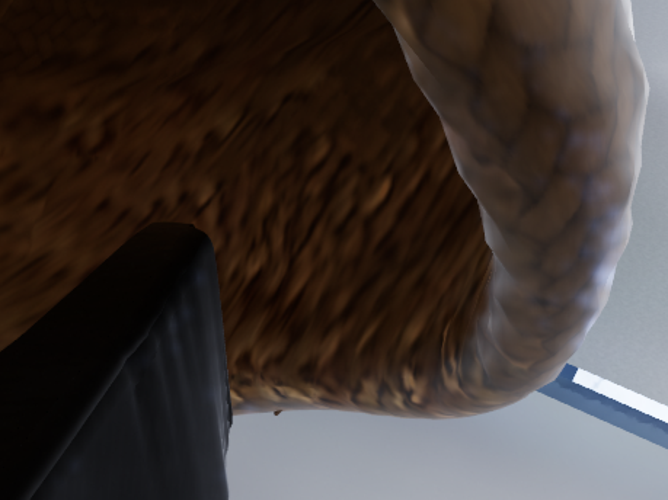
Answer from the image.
**Determine if the end effector, advanced 8 cm along its pointing direction, would still be short of the spot at [431, 210].**
no

**Q: how far are the fingertips from the spot at [22, 220], in centimeters? No need to be exact. Answer in a sentence.**
The Euclidean distance from the gripper fingertips to the spot at [22, 220] is 15 cm.

**Which way to the spot at [102, 257] from the tool tip, left or right? Answer in a sentence.**
To reach the spot at [102, 257], the hand has to go left.

**I need the approach-axis distance from the fingertips to the spot at [102, 257]. Measure in centimeters. No need to be exact. Answer in a sentence.**
Measured along the approach axis, the fingertips are short of the spot at [102, 257] by 10 cm.

